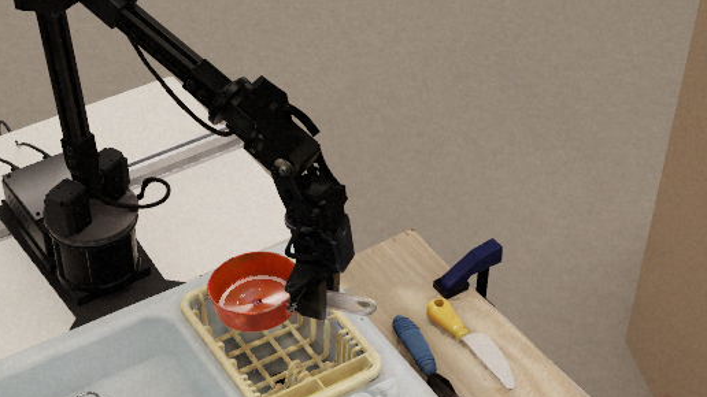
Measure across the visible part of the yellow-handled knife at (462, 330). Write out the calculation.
Real size ≈ 12.1 cm
Opposite edges: (430, 301), (513, 377)
Apparent size = √((513 - 430)² + (377 - 301)²) = 113 px
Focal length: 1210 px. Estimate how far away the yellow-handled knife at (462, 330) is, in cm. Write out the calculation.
Distance = focal length · real size / apparent size = 1210 · 12.1 / 113 = 129.6 cm
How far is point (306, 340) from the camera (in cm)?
121.7
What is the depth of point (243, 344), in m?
1.21
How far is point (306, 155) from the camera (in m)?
1.02
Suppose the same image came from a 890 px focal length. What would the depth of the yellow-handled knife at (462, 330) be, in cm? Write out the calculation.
Distance = focal length · real size / apparent size = 890 · 12.1 / 113 = 95.3 cm
